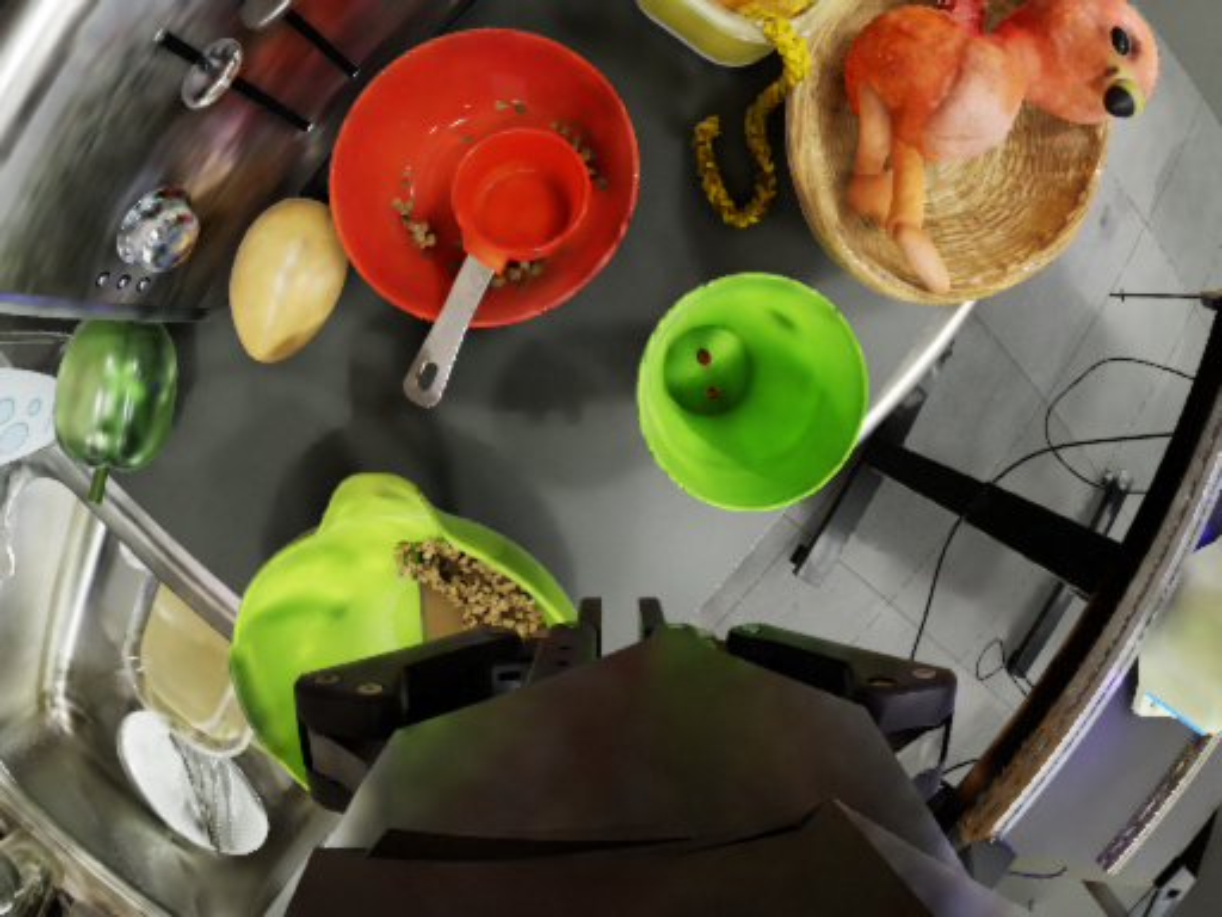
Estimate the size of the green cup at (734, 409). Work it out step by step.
Physical size ≈ 8.7 cm
Endpoints: (668, 476), (836, 308)
Size in pixels = √((836 − 668)² + (476 − 308)²) = 238 px
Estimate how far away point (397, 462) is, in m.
0.331
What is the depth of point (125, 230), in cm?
18.2
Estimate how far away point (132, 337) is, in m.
0.257
